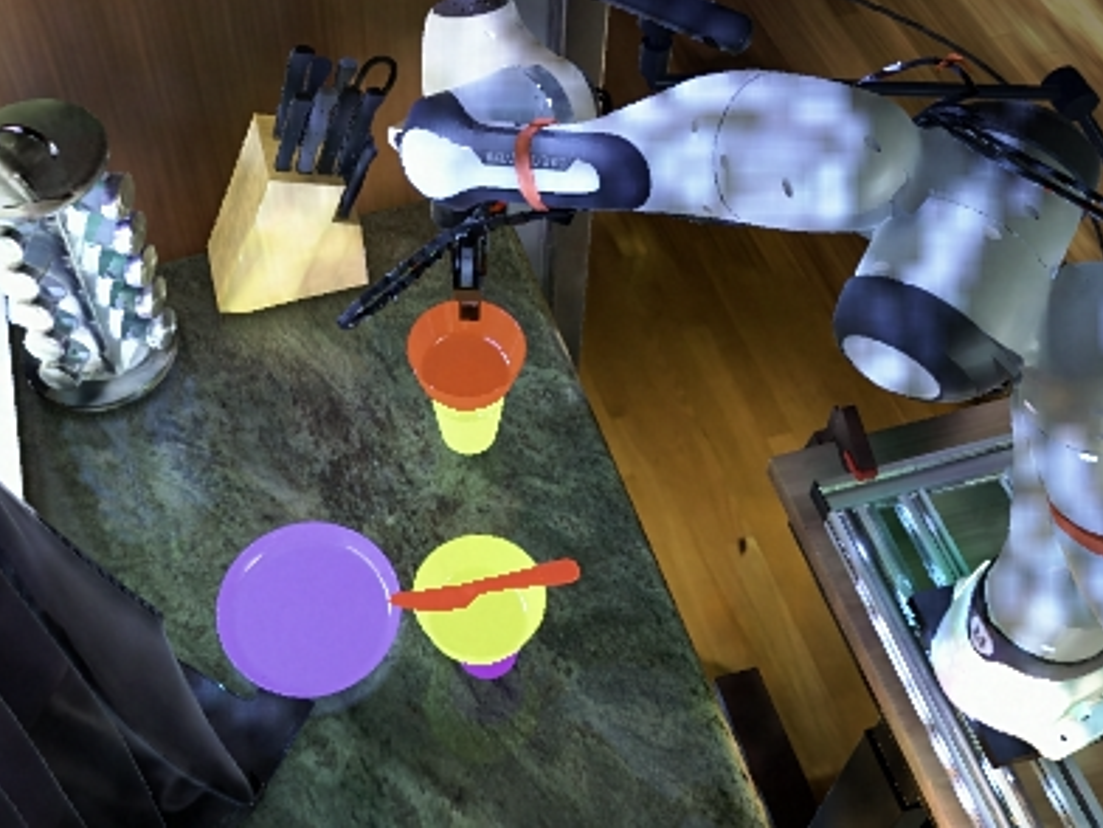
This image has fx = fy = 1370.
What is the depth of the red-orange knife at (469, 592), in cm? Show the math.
Real size ~ 16.5 cm
Opposite edges: (400, 606), (579, 570)
Apparent size = sqrt((579 - 400)**2 + (606 - 570)**2) = 183 px
Distance = focal length * real size / apparent size = 1370 * 16.5 / 183 = 123.5 cm
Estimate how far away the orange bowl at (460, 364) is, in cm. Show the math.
Real size ~ 11.9 cm
Opposite edges: (408, 356), (526, 356)
Apparent size = 526 - 408 = 118 px
Distance = focal length * real size / apparent size = 1370 * 11.9 / 118 = 138.2 cm
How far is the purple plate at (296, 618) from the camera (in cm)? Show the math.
Real size ~ 18.2 cm
Opposite edges: (245, 674), (373, 545)
Apparent size = sqrt((373 - 245)**2 + (674 - 545)**2) = 182 px
Distance = focal length * real size / apparent size = 1370 * 18.2 / 182 = 137.0 cm
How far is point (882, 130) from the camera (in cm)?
88.9
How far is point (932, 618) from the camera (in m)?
1.39
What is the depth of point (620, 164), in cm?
99.5
